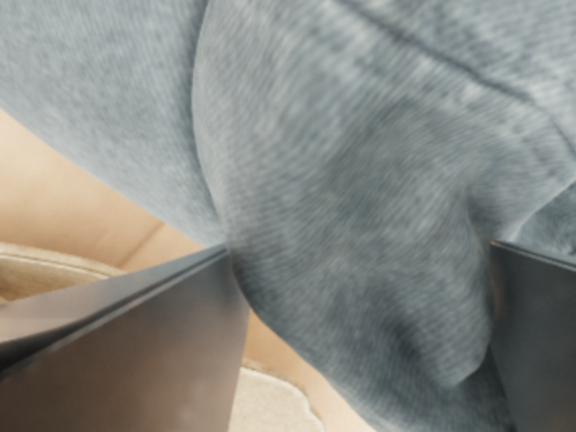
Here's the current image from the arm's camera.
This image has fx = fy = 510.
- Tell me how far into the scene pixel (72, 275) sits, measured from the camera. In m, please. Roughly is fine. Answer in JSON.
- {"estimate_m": 0.17}
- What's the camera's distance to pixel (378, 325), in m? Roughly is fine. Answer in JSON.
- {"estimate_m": 0.09}
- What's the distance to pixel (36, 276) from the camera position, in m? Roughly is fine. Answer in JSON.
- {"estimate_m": 0.18}
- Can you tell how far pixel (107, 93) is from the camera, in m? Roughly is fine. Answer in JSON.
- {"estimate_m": 0.10}
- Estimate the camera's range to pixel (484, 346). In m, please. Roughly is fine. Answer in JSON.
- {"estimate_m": 0.08}
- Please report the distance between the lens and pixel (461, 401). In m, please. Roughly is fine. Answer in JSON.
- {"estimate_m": 0.09}
